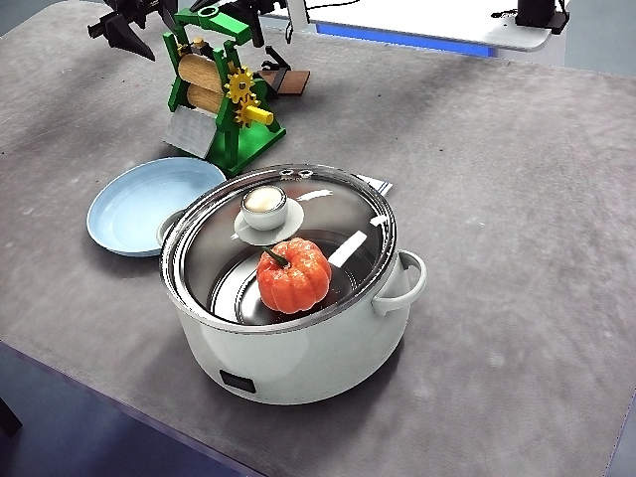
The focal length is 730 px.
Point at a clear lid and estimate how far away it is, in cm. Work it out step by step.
Position in the image: (323, 238)
Edge pixels: (160, 276), (391, 218)
Apparent size = sqrt((391 - 160)**2 + (276 - 218)**2) = 238 px
True size ~ 23.4 cm
Depth = focal length * true size / apparent size = 730 * 23.4 / 238 = 71.8 cm
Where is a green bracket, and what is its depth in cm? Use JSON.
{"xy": [187, 17], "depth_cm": 100.5}
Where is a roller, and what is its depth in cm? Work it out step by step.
Position in the image: (189, 72)
Edge pixels: (199, 85), (208, 59)
Apparent size = sqrt((208 - 199)**2 + (85 - 59)**2) = 28 px
True size ~ 3.9 cm
Depth = focal length * true size / apparent size = 730 * 3.9 / 28 = 101.7 cm
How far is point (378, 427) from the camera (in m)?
0.714
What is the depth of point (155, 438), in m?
1.649
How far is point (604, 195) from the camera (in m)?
0.896
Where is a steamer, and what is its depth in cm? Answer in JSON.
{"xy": [335, 355], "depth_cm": 68.3}
